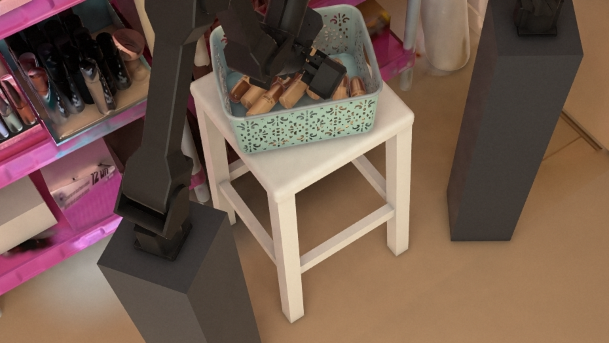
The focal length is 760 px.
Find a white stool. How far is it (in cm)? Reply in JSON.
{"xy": [325, 158], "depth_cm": 131.3}
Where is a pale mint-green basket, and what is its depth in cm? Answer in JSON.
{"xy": [249, 142], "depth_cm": 128.3}
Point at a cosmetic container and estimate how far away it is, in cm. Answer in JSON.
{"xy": [57, 107], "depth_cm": 139.6}
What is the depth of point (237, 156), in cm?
179.5
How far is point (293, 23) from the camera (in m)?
1.139
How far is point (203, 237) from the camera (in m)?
1.093
